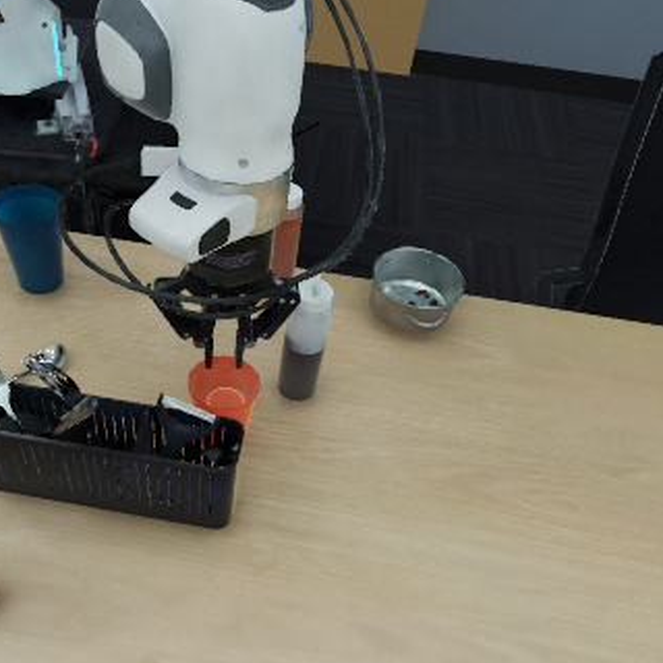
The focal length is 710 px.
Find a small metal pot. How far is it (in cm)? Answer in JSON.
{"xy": [415, 272], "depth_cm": 97.2}
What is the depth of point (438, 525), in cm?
73.3
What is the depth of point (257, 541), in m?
0.706
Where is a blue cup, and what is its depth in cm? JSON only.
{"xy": [25, 247], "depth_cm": 84.8}
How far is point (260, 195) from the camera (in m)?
0.523
